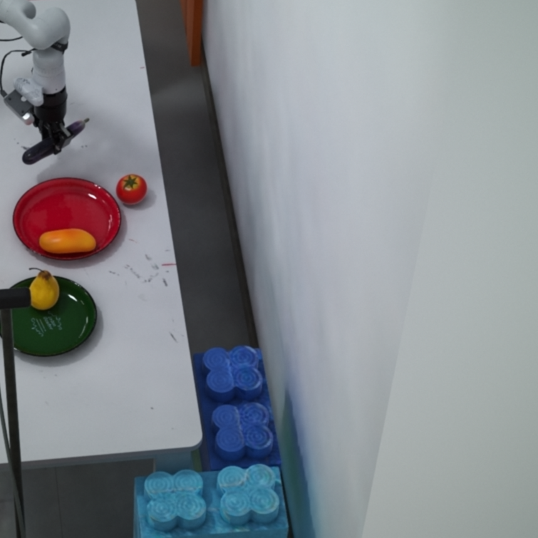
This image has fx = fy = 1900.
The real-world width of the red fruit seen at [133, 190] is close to seven centimetres.
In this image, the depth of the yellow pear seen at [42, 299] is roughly four hundred twenty centimetres.
